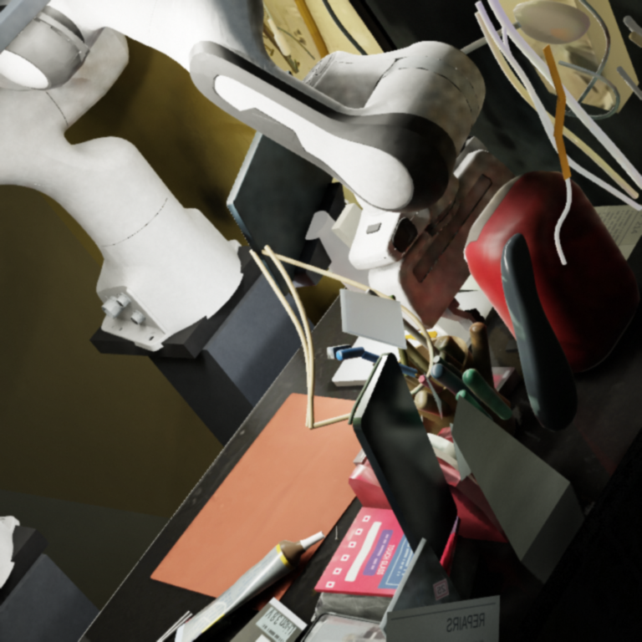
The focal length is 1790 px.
What's the distance to the dark phone located at x=405, y=477 from the camera position (cm)? Round it. Spell it out.
=> one hundred fifty centimetres
Does the gap between the lens and the point at x=474, y=505 exceed 400 centimetres?
=> no
How far into the scene is the silver glue tube located at x=251, y=580, counting from the camera (cm)? Round it. Spell it out.
=> one hundred seventy centimetres
Judging from the image, how far is the dark phone located at x=405, y=477 from the silver glue tube located at x=251, y=580 (cm)? Round it. Spell it out.
=> twenty-seven centimetres
What's the camera's distance to the point at x=315, y=247 (cm)? Round it. Spell it out.
=> one hundred seventy-six centimetres
Depth of the point at x=369, y=24 from the viewer (cm)? Round it. Spell it out.
=> one hundred eighty-eight centimetres
